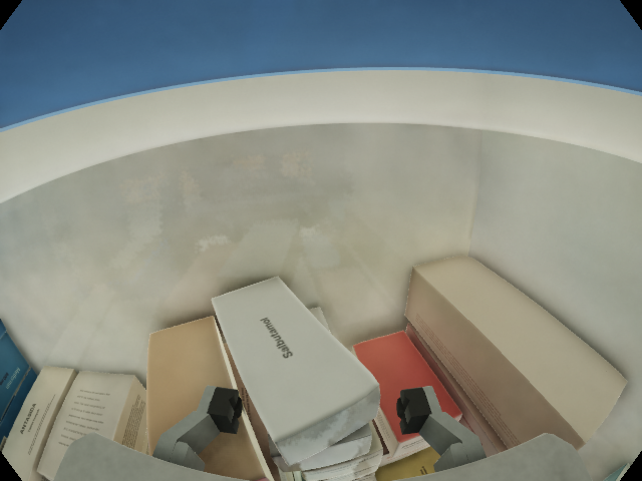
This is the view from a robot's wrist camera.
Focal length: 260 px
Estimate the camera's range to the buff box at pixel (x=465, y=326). Approximately 163 mm.
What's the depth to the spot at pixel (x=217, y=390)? Approximately 100 mm.
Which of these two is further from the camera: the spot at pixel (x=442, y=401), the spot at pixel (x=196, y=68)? The spot at pixel (x=442, y=401).
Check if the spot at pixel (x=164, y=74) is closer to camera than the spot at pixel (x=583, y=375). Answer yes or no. Yes.
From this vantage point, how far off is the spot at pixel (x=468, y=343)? Approximately 159 mm.
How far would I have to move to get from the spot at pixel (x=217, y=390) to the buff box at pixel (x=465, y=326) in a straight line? Approximately 163 mm.
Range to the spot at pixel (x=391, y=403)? Approximately 172 mm.
